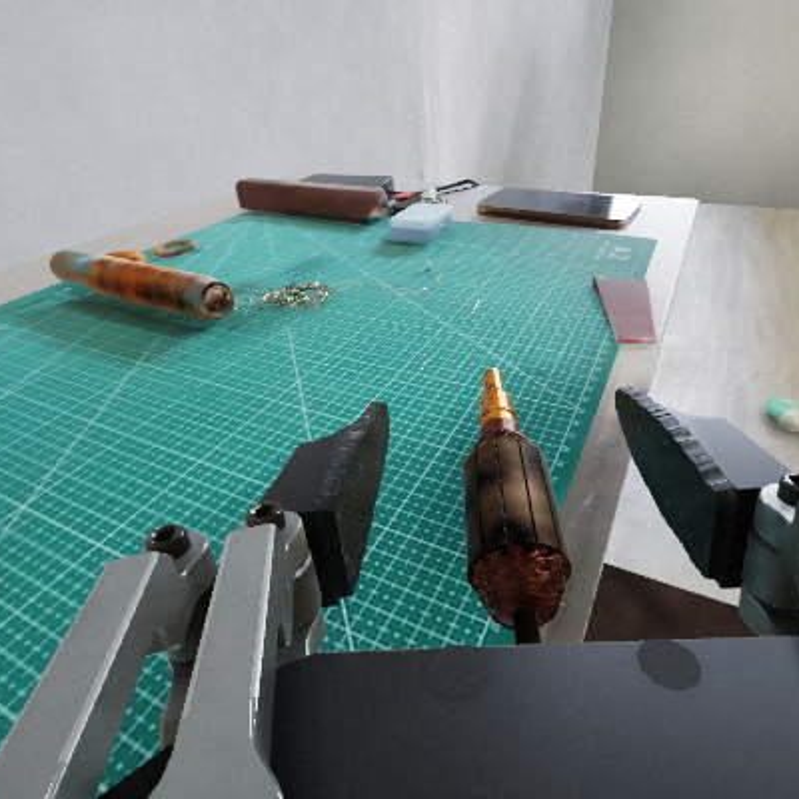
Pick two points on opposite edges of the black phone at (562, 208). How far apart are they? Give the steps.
Actual size ~ 16.3 cm
Opposite edges: (477, 201), (636, 215)
Size in pixels = sqrt((636 - 477)**2 + (215 - 201)**2) = 160 px
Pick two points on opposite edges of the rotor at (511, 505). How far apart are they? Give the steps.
Actual size ~ 3.1 cm
Opposite edges: (463, 508), (557, 504)
Size in pixels = sqrt((557 - 463)**2 + (508 - 504)**2) = 94 px
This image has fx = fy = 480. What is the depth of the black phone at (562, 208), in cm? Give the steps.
Depth = focal length * actual size / size in pixels = 480 * 16.3 / 160 = 48.9 cm
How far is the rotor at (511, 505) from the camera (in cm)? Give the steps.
Depth = focal length * actual size / size in pixels = 480 * 3.1 / 94 = 15.8 cm
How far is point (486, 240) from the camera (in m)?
0.446
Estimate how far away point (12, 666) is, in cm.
15.0
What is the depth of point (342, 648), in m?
0.150
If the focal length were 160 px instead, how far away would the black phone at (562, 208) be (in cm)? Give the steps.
Depth = focal length * actual size / size in pixels = 160 * 16.3 / 160 = 16.3 cm
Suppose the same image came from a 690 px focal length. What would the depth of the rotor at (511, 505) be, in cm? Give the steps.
Depth = focal length * actual size / size in pixels = 690 * 3.1 / 94 = 22.8 cm
